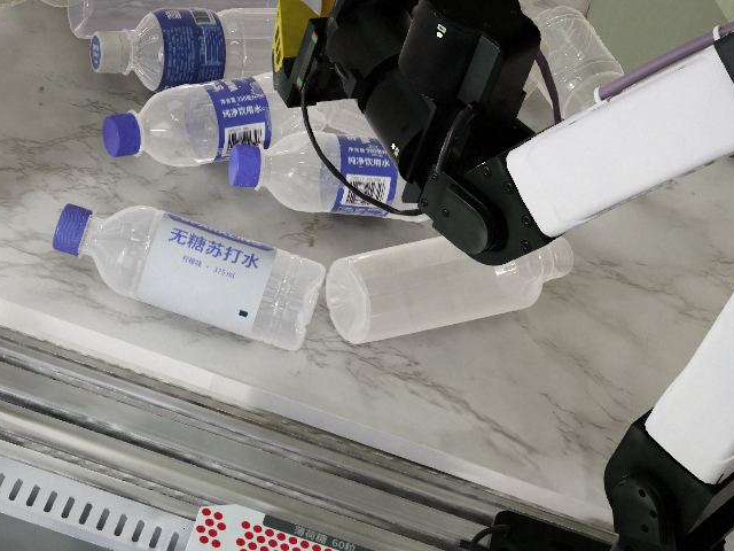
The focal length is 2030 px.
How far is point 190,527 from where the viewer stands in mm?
1221

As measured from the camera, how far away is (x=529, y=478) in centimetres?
132.2

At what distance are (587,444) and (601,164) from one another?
299mm

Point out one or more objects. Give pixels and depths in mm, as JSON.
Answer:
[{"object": "clear plastic bottle", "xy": [247, 280], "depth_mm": 1301}]

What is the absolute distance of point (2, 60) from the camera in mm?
1474

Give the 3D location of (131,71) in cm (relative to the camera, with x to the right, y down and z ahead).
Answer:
(-17.5, -15.1, 150.4)

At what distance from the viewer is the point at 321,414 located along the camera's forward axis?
131.7 centimetres

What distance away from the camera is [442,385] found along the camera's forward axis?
4.463 feet

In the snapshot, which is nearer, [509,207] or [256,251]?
[509,207]

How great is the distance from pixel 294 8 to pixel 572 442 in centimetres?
34.3

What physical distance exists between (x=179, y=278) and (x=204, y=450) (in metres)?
0.11

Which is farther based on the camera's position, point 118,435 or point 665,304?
point 665,304

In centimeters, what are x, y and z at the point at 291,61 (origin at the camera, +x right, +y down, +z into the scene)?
(-4.9, -13.8, 131.4)

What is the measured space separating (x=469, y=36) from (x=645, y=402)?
366 millimetres

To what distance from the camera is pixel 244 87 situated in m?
1.43

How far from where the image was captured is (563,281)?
4.814ft

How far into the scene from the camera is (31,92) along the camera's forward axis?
145.8 centimetres

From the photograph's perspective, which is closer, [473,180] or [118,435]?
[473,180]
